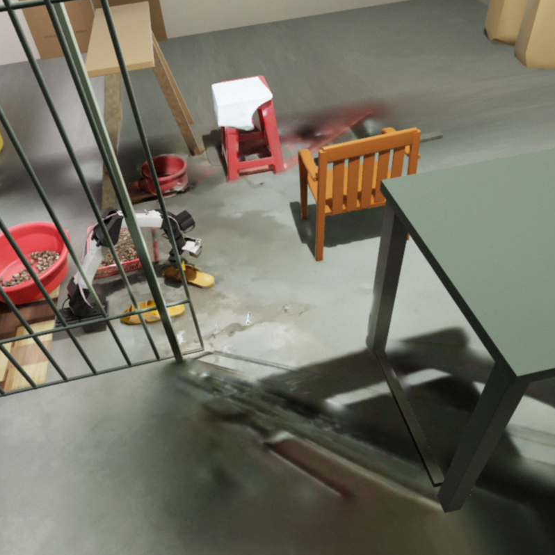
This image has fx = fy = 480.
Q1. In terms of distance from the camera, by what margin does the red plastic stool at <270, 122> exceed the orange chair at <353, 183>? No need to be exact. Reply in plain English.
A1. The range offset of the red plastic stool at <270, 122> beyond the orange chair at <353, 183> is 0.6 m.

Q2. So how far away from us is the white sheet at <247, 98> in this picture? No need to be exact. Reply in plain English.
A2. The camera is separated from the white sheet at <247, 98> by 2.4 m.

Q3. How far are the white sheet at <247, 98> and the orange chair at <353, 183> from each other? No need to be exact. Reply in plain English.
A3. The estimated distance from the orange chair at <353, 183> to the white sheet at <247, 98> is 0.8 m.

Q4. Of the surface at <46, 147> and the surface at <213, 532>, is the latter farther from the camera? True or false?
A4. false

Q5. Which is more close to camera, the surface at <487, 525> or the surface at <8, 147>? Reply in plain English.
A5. Between the surface at <487, 525> and the surface at <8, 147>, the one closer to the camera is the surface at <487, 525>.

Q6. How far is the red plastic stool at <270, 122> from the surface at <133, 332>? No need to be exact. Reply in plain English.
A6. Measured in 3D, the distance from the red plastic stool at <270, 122> to the surface at <133, 332> is 1.3 m.

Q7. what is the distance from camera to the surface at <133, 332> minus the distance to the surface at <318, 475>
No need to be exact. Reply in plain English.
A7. The surface at <133, 332> sits deeper in the scene than the surface at <318, 475>, by 0.4 m.

